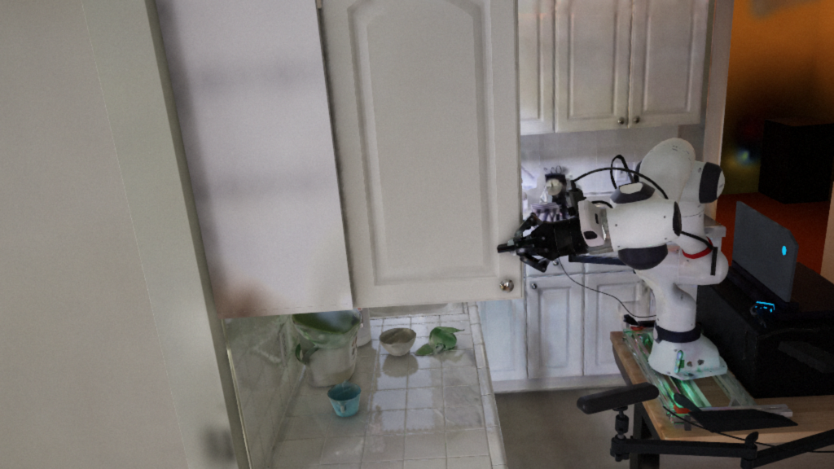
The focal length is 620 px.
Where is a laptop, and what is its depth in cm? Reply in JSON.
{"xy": [786, 291], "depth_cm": 178.7}
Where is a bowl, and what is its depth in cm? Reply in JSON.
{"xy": [394, 339], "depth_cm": 218.3}
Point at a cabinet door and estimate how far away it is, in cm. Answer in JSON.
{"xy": [549, 283], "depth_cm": 322.7}
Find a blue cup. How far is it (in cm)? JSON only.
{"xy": [350, 393], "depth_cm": 185.8}
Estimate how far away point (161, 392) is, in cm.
137.6
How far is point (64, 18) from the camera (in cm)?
113.4
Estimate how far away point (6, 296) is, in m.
1.308
